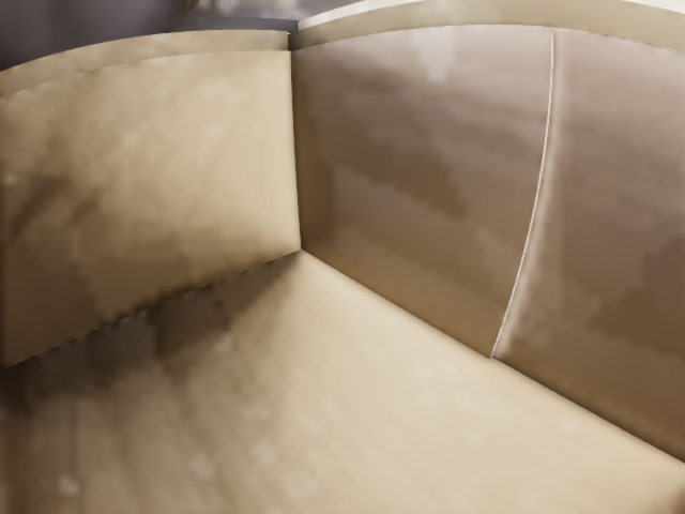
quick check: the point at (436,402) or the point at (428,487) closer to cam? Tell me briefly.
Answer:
Looks like the point at (428,487).
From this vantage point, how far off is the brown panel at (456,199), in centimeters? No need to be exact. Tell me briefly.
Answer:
Looks like 40 cm.
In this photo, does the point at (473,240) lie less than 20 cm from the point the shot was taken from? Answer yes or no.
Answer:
no
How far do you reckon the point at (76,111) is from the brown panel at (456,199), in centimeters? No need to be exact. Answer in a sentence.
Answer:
It comes to 58 cm.
